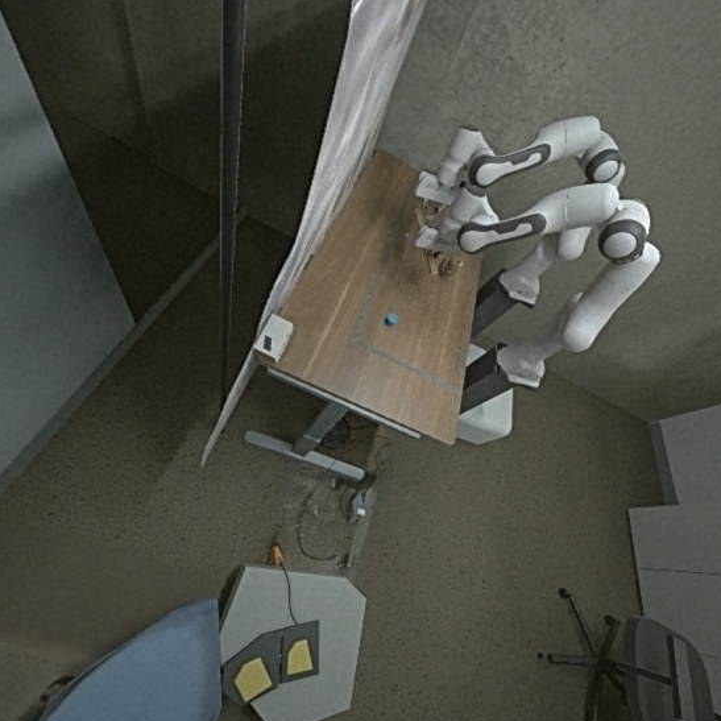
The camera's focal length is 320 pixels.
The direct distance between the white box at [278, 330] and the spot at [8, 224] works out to 72.6 centimeters.
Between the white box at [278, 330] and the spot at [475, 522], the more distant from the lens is the spot at [475, 522].
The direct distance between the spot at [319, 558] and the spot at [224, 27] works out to 178.8 centimeters.
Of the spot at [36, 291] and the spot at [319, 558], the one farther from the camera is the spot at [319, 558].
